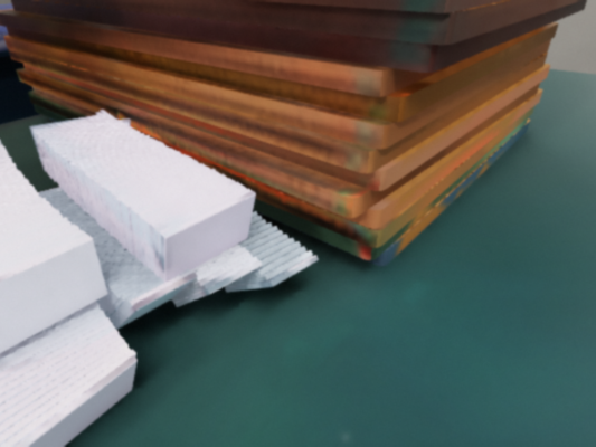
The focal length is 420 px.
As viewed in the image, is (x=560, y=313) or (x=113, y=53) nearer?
(x=560, y=313)

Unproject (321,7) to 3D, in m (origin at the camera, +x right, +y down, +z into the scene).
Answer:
(0.007, -0.069, 0.135)

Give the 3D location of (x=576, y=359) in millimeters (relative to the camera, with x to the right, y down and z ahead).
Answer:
(89, 44, 139)

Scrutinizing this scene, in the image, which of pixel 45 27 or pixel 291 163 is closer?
pixel 291 163

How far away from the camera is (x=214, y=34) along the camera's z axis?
0.17 m

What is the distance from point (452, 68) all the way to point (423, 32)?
54 millimetres

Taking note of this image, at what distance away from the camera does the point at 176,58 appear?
182 millimetres

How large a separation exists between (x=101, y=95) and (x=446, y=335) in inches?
9.04

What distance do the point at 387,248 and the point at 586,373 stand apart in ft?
0.25

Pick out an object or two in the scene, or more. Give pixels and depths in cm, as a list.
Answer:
- orange-brown tray [295,174]: 15.9 cm
- brown tray [319,47]: 14.3 cm

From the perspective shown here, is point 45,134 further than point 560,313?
Yes

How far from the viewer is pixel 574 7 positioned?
0.24 metres

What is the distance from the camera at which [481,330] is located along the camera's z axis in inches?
5.87

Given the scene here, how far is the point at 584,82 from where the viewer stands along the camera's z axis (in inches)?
17.26

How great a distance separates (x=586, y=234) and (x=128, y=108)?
0.24 metres

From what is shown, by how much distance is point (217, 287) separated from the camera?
0.13 meters

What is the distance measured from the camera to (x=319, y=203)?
0.15 m

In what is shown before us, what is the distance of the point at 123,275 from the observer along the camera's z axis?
0.434 ft
